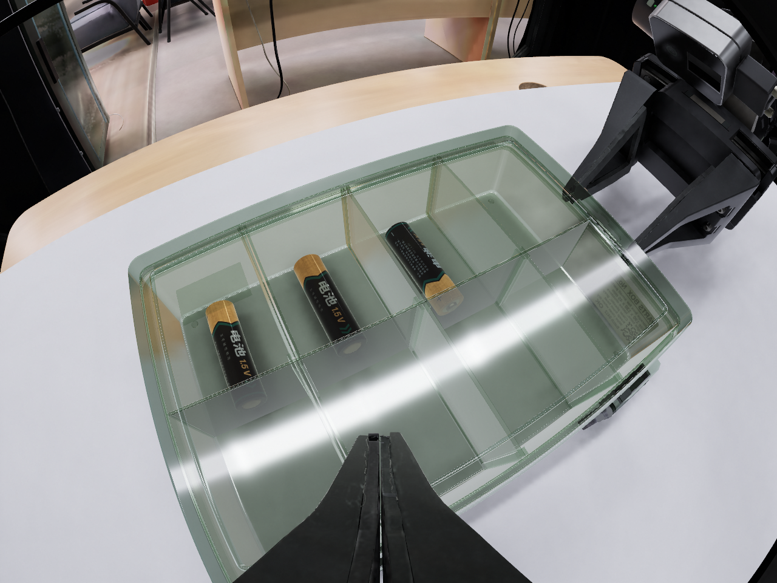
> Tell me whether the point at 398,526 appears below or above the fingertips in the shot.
Below
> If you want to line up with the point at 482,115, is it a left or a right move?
Right
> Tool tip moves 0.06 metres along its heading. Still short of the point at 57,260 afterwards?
Yes
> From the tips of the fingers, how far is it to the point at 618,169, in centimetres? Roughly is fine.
20 centimetres
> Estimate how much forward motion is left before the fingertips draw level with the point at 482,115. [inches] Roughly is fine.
9 inches
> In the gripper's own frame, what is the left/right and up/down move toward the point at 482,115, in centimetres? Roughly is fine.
Right: 8 centimetres and up: 10 centimetres
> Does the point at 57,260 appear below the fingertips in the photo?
No
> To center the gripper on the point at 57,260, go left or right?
Left
